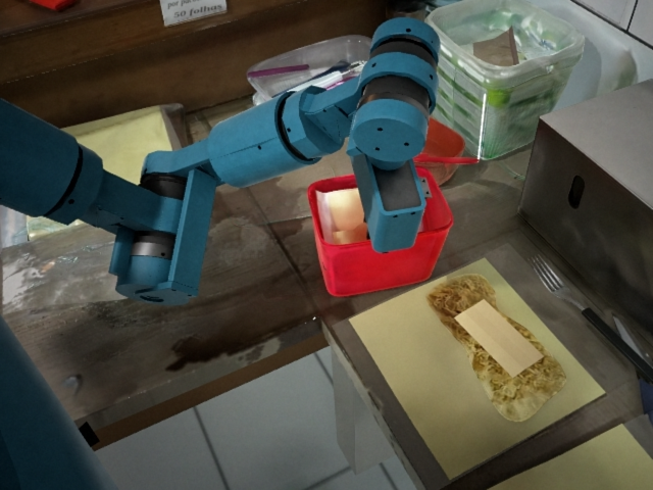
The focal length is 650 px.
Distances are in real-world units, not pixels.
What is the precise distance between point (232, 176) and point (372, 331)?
11.59 inches

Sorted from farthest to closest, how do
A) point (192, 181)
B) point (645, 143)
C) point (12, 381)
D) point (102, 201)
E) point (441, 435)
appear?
point (645, 143)
point (441, 435)
point (192, 181)
point (102, 201)
point (12, 381)

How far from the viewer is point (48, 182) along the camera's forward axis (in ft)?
1.770

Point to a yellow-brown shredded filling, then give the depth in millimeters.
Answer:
[544, 382], 728 millimeters

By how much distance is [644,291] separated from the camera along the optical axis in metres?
0.744

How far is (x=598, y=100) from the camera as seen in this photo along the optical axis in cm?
82.6

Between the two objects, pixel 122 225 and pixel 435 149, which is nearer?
pixel 122 225

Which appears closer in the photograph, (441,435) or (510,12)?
(441,435)

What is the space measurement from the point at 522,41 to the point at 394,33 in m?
0.596

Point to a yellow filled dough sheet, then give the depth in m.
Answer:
[434,404], 0.726 m

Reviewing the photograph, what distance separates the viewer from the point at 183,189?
65.7 centimetres

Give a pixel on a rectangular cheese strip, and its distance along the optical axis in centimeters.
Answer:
(503, 347), 75.7 centimeters

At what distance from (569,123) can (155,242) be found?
0.517 metres

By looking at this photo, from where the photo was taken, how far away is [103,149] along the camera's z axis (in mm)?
982

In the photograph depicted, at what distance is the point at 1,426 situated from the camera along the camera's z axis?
126mm

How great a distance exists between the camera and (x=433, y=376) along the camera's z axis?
2.463 ft

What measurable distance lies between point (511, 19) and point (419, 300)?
503 mm

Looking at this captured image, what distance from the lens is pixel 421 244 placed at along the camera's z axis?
30.26 inches

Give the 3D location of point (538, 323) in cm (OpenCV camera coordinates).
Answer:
(26.1, 9.6, 79.5)

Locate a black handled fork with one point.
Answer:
(617, 343)

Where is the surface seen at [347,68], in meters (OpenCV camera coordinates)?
(0.038, -0.319, 1.171)
